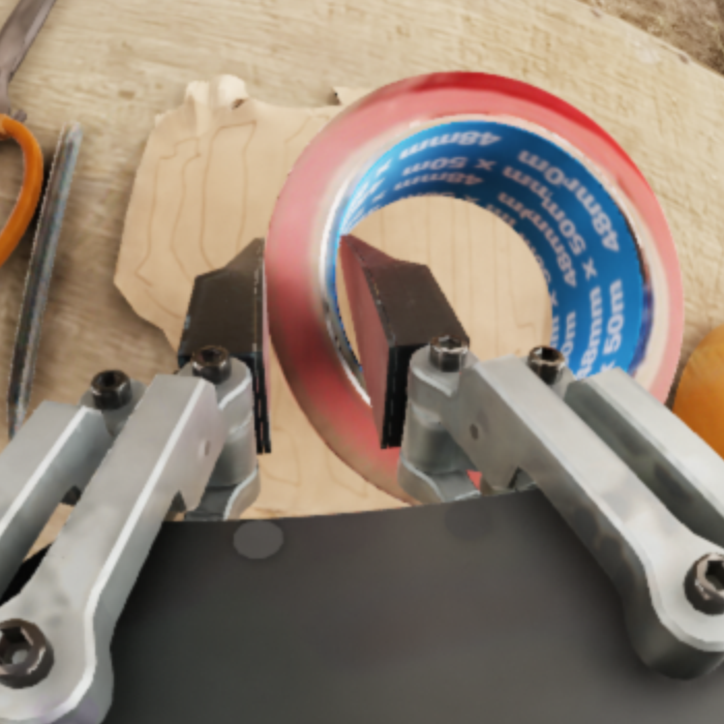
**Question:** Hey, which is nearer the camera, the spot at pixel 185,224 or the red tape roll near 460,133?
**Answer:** The red tape roll near 460,133.

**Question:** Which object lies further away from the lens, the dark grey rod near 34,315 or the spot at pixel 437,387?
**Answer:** The dark grey rod near 34,315.

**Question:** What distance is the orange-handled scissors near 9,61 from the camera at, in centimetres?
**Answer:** About 18.5 cm.

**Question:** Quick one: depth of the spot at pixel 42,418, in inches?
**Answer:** About 2.0 in.

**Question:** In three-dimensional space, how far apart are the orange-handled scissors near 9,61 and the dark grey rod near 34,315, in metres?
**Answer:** About 0.122 m.

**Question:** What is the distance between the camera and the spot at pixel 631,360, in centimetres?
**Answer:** About 12.0 cm.

